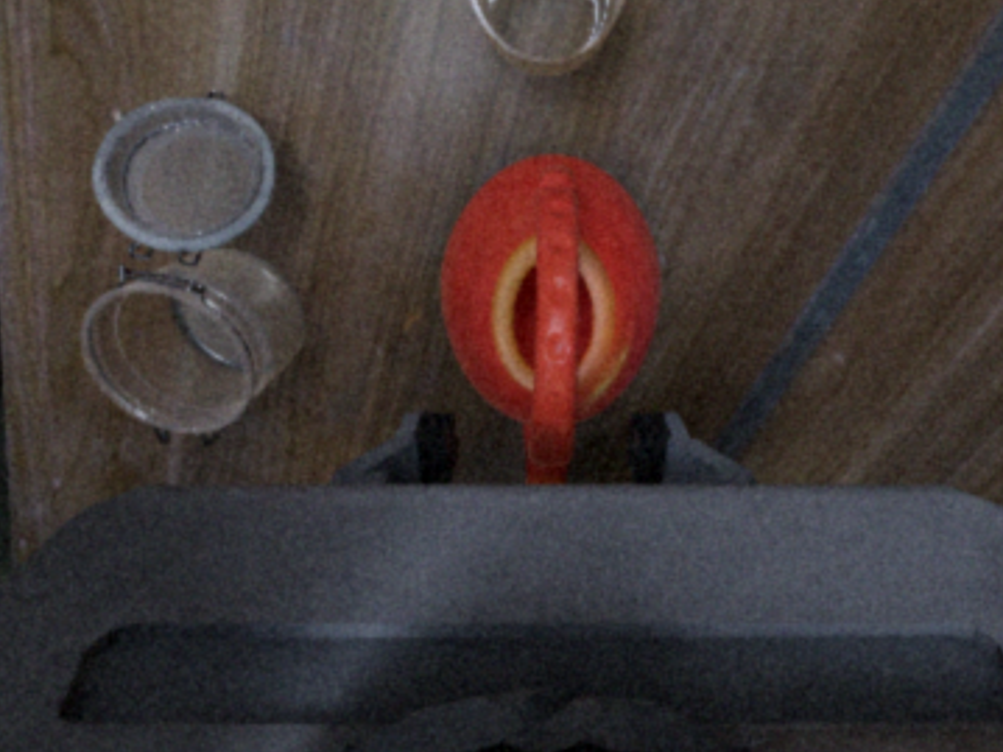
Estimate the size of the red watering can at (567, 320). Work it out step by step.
Actual size ≈ 12.5 cm
Endpoints: (488, 180), (614, 401)
Apparent size = √((614 - 488)² + (401 - 180)²) = 254 px
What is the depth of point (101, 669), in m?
0.084
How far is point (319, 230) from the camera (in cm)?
30.9
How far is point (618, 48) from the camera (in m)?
0.267
